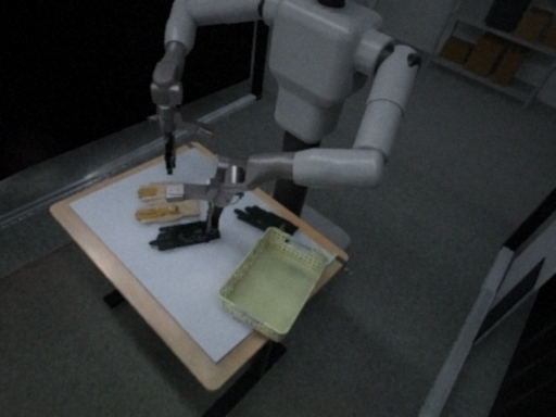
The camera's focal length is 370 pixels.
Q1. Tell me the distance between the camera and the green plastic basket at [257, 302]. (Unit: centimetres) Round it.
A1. 104

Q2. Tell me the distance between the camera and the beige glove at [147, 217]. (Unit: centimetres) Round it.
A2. 117

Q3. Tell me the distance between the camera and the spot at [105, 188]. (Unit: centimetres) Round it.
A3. 126

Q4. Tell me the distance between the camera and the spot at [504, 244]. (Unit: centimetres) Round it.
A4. 214

